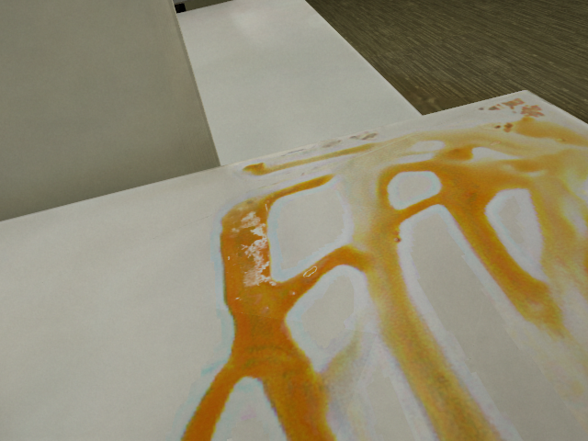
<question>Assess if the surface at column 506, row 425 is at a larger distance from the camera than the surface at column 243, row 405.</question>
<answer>no</answer>
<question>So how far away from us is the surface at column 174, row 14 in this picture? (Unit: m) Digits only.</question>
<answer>0.311</answer>
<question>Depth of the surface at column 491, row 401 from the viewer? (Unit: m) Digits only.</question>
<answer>0.173</answer>
